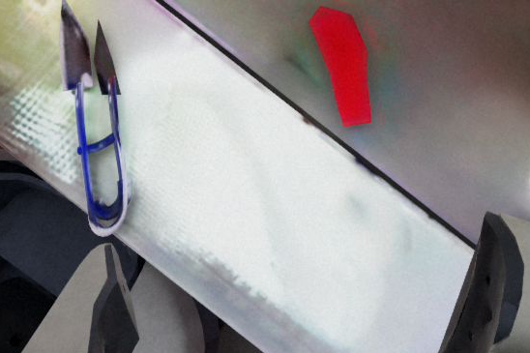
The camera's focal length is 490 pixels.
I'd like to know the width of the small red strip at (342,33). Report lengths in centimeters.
2 centimeters
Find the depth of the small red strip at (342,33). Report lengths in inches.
11 inches
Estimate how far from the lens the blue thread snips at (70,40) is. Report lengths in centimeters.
27 centimeters
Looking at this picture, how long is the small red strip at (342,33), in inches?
3 inches
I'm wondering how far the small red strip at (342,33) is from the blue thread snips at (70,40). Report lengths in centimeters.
15 centimeters
